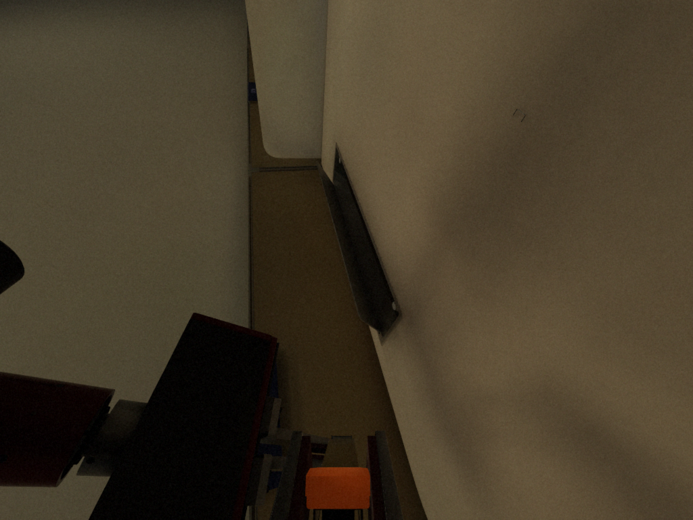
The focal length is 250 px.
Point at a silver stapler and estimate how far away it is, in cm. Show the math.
Location: (348, 483)
Opposite edges: (305, 477), (370, 477)
Span in pixels = 370 - 305 = 65 px
Actual span ≈ 2.0 cm
Distance from the camera = focal length * actual span / span in pixels = 250 * 2.0 / 65 = 7.7 cm
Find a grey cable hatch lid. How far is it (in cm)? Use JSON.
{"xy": [357, 287], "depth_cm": 47.1}
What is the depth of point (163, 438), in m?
0.146
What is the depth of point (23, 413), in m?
0.122
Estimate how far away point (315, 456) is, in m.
0.197
